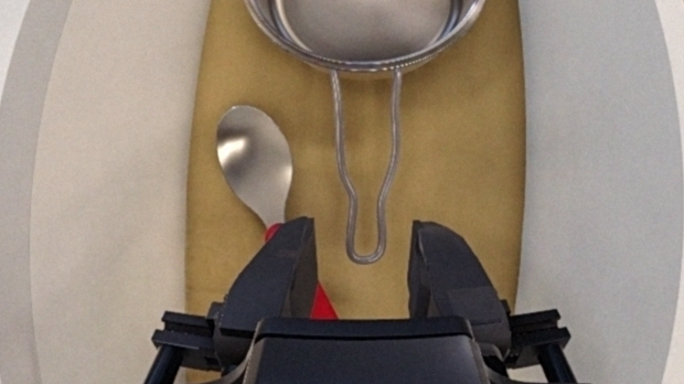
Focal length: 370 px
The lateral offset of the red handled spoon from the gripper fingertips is two inches to the left.
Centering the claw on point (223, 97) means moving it two inches to the left and one inch up.
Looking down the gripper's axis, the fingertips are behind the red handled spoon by two inches.
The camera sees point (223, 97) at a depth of six inches.
